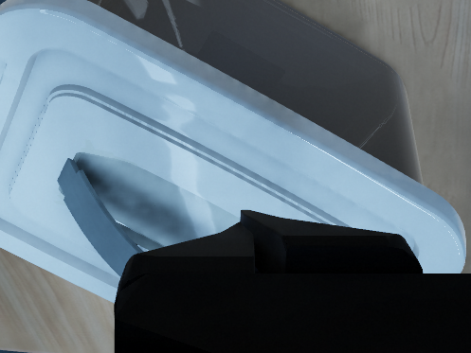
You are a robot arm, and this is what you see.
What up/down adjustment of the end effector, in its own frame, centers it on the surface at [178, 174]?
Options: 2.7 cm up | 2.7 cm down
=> 2.7 cm down
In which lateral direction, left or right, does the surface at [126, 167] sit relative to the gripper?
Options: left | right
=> left
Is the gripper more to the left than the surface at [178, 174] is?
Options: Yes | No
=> No
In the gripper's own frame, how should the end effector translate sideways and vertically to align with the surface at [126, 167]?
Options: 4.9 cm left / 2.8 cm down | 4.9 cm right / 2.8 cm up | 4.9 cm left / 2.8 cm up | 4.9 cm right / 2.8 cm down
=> 4.9 cm left / 2.8 cm down
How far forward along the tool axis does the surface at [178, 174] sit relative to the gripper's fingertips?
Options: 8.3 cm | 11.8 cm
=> 11.8 cm
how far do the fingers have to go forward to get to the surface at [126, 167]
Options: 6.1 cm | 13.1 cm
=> 13.1 cm
